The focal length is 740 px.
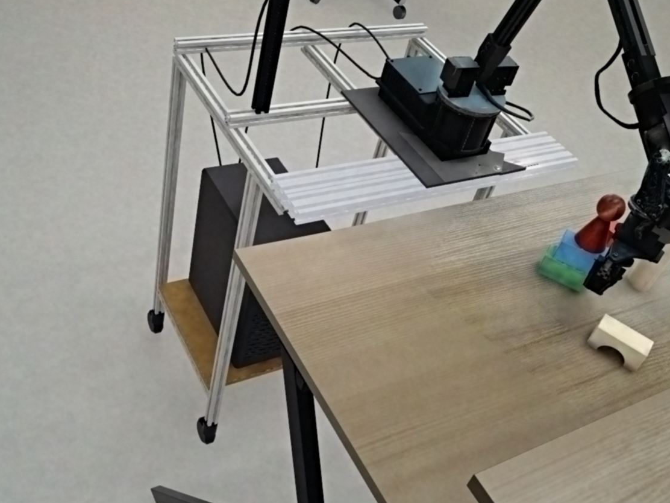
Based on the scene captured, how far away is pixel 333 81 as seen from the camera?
1.244m

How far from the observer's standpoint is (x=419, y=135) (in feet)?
3.588

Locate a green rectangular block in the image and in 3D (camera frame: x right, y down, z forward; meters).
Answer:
[572,278], at (0.292, 0.034, 0.917)

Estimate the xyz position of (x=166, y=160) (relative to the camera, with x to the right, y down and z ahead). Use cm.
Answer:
(-30.5, -16.5, 132.5)

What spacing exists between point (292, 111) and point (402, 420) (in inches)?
21.19

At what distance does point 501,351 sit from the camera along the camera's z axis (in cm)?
81.9

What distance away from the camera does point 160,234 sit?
1.446 m

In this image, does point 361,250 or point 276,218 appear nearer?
point 361,250

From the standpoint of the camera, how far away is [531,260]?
37.37 inches

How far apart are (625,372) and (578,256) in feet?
0.479

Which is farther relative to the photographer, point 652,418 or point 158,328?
point 158,328

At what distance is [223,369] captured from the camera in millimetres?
1312

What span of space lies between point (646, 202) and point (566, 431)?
24.7cm

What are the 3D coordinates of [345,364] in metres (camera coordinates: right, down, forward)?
(0.011, 0.116, 0.756)

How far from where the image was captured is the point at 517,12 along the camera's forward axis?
3.025ft

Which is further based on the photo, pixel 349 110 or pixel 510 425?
pixel 349 110

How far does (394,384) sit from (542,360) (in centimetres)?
18.4

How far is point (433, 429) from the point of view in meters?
0.722
